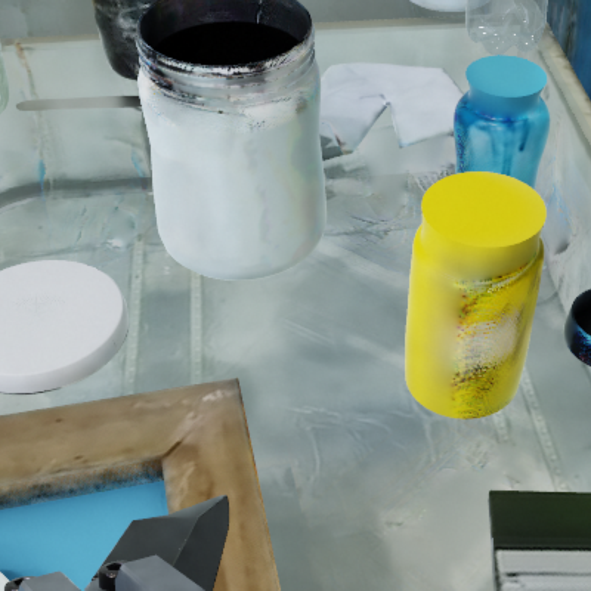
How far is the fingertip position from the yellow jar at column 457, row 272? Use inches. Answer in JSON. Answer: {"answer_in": 8.4}
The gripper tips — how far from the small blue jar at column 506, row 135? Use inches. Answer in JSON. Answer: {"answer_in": 14.2}
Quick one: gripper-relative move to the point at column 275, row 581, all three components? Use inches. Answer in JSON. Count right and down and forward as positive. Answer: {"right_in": -2.1, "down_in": 3.6, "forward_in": 6.5}
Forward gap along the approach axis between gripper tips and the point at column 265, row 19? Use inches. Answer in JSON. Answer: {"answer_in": 13.2}
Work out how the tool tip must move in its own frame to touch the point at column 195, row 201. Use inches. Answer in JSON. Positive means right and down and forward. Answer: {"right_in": -4.2, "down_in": -2.0, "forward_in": 12.0}
